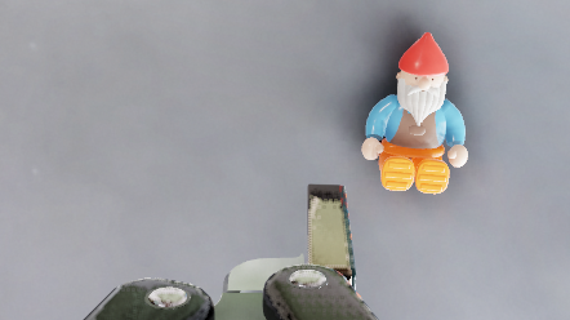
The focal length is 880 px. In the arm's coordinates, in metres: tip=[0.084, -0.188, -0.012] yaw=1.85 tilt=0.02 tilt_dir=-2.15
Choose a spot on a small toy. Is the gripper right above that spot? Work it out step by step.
Small toy: at (423, 111)
Going straight down, the gripper lands at: (432, 146)
Gap right in the image ≈ -0.004 m
Gap up in the image ≈ 0.009 m
Image right, in the arm's axes = (cos(yaw), sin(yaw)) = (cos(1.85), sin(1.85)) = (-0.276, 0.961)
Image up, in the arm's axes = (-sin(yaw), cos(yaw)) = (-0.961, -0.276)
Move = gap right × image right + gap up × image up = -0.004 × (-0.276, 0.961) + 0.009 × (-0.961, -0.276) = (-0.008, -0.006) m
Goal = tip + move = (0.084, -0.188) + (-0.008, -0.006) = (0.076, -0.194) m
Distance to move = √((-0.008)² + (-0.006)²) = 0.010 m
Lined up (within 0.02 m)? 0.010 < 0.02, so yes
